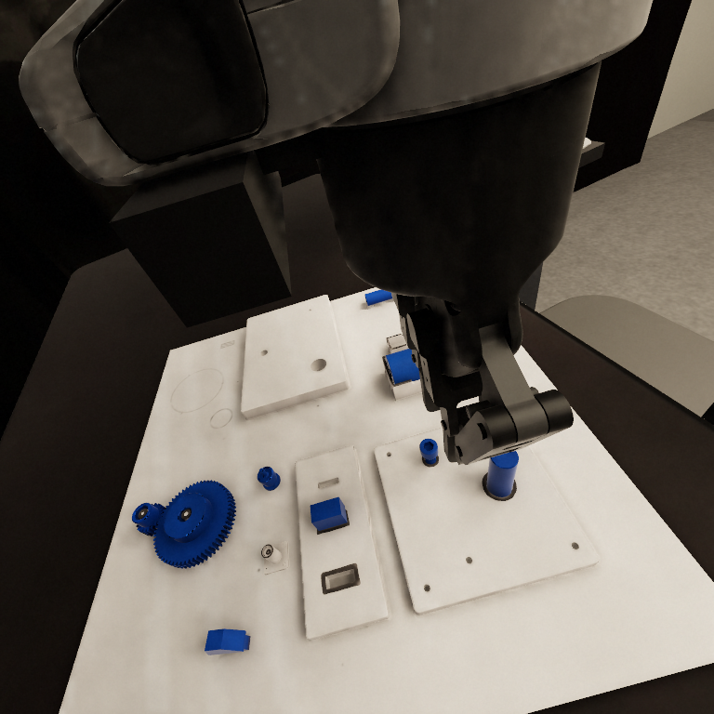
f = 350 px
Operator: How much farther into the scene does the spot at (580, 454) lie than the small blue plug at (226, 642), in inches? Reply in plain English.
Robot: 1.9in farther.
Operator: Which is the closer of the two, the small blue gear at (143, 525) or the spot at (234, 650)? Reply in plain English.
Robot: I'd say the spot at (234, 650).
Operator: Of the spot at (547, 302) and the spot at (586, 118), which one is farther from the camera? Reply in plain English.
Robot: It's the spot at (547, 302).
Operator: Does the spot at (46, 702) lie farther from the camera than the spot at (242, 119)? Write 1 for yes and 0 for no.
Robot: 1
